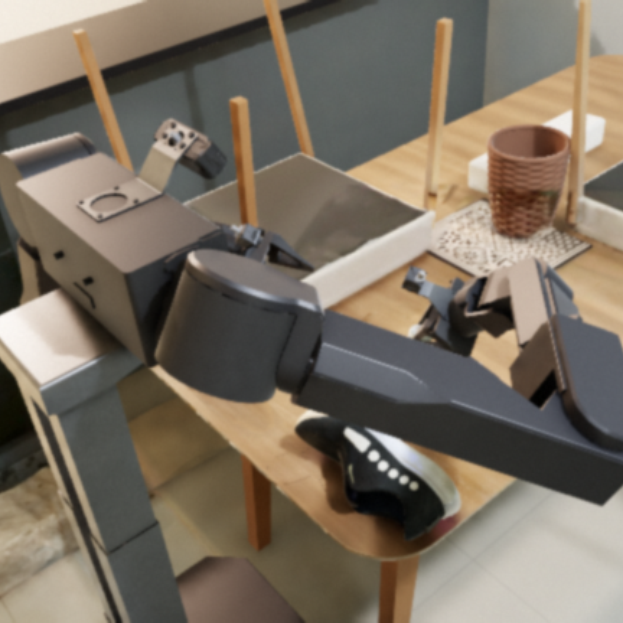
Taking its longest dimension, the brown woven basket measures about 0.23 m.
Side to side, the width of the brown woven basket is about 0.15 m.
